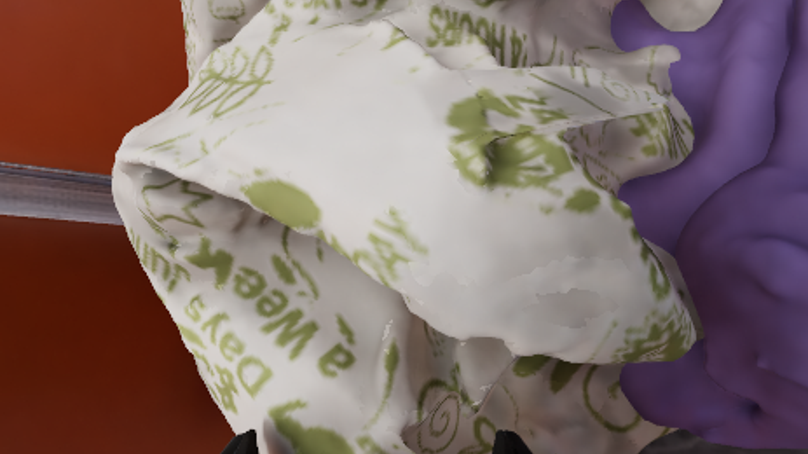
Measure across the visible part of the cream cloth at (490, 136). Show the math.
Physical size ~ 12.8 cm
Edge pixels: (183, 91), (676, 164)
Size in pixels = sqrt((676 - 183)**2 + (164 - 91)**2) = 498 px
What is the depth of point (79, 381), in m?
0.358
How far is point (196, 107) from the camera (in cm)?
9.1
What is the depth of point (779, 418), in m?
0.100
